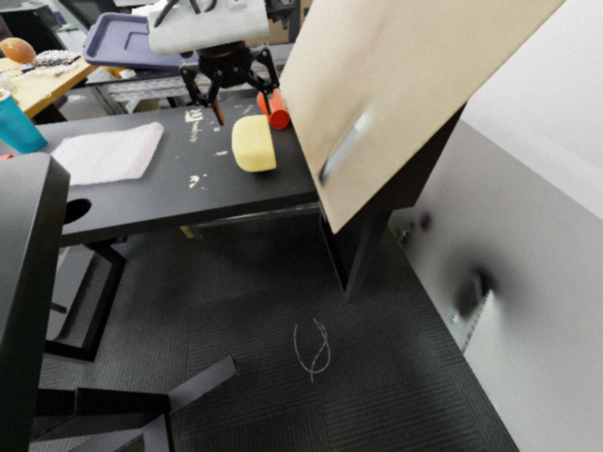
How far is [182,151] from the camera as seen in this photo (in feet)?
1.848

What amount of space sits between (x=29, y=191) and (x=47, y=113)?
4.018 ft

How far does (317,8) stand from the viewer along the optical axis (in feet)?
1.864

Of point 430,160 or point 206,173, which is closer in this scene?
point 430,160

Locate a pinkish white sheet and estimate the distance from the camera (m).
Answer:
[125,154], 0.527 m

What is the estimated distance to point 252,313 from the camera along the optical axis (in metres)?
1.039

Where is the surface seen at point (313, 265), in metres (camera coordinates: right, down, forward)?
(0.062, 0.207, 1.183)

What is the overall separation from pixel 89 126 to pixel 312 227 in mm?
1017

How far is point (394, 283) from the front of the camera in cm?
110.1

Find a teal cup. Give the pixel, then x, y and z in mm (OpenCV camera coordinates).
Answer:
(24, 134), at (-692, -230, 559)

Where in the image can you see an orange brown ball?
(16, 46)

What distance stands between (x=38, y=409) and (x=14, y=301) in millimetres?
443

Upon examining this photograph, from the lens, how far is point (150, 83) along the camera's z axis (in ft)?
2.284

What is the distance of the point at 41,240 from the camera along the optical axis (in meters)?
0.178

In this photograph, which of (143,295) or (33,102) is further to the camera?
(143,295)

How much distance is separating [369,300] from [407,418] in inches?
16.69

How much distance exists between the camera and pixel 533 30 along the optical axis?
179 mm

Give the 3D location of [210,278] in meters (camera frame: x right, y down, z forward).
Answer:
(-0.472, 0.271, 1.158)

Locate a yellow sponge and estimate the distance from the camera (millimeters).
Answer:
(256, 156), 418 millimeters

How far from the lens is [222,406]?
2.722 ft

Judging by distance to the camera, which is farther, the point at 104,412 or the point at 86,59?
the point at 86,59
